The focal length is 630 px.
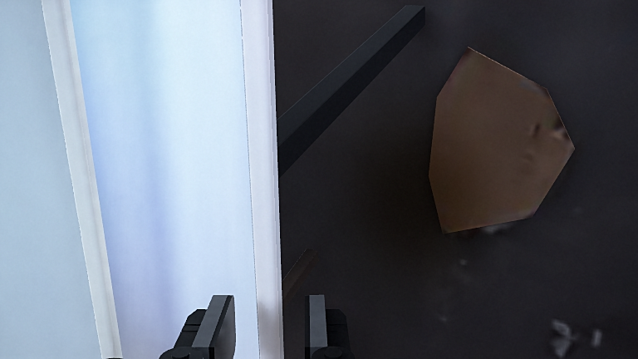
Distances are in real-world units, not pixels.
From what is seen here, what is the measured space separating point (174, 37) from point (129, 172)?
65 millimetres

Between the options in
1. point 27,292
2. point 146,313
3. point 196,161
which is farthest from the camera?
point 27,292

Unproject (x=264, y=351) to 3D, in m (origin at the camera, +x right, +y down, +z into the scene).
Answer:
(-0.020, 0.063, 0.232)

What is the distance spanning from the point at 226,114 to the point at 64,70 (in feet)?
0.18

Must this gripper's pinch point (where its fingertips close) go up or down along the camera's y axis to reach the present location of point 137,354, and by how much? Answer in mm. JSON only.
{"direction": "down", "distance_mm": 34}

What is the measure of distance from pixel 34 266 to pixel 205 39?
0.518 feet

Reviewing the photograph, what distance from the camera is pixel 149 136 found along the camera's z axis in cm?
24.4

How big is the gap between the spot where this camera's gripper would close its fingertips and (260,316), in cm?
1.2

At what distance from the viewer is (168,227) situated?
261 millimetres

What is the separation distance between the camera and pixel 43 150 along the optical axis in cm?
26.5

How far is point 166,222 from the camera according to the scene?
0.852ft

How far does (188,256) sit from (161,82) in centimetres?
7.5

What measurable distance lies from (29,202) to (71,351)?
8.6 cm

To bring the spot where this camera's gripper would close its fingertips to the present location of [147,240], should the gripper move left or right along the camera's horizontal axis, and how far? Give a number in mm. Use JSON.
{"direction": "left", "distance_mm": 56}

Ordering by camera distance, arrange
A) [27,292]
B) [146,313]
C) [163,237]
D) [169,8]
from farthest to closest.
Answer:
1. [27,292]
2. [146,313]
3. [163,237]
4. [169,8]

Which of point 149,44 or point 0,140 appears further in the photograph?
point 0,140

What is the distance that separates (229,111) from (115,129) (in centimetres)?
5.6

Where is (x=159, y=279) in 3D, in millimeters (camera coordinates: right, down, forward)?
(-70, 44, 277)

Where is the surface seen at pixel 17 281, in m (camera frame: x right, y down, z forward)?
(-0.148, 0.050, 0.311)

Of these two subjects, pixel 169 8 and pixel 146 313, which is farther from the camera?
pixel 146 313

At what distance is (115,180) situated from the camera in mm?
262

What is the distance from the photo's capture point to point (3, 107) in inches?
10.32

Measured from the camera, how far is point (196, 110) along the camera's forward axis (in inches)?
9.01

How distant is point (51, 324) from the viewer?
1.039 ft

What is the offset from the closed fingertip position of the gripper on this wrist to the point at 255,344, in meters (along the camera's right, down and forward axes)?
(-0.010, 0.019, 0.055)

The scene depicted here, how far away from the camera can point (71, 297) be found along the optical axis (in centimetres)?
30.1

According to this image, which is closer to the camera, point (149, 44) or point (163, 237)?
point (149, 44)
